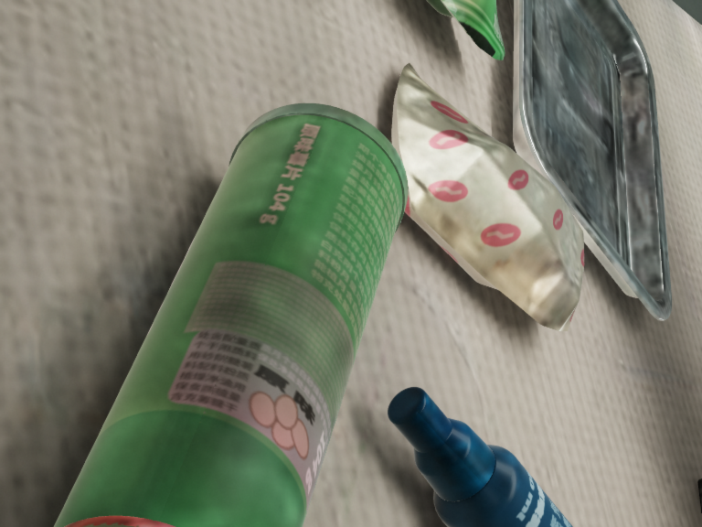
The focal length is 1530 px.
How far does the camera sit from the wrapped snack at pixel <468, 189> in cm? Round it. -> 70
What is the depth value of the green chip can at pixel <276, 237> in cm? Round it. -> 48
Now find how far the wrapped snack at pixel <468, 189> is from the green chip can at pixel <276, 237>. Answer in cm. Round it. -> 23
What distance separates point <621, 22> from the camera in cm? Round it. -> 103
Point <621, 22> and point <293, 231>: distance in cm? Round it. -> 61
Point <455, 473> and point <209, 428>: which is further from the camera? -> point <455, 473>
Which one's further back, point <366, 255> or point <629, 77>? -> point <629, 77>
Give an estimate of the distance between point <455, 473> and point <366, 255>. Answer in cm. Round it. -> 13
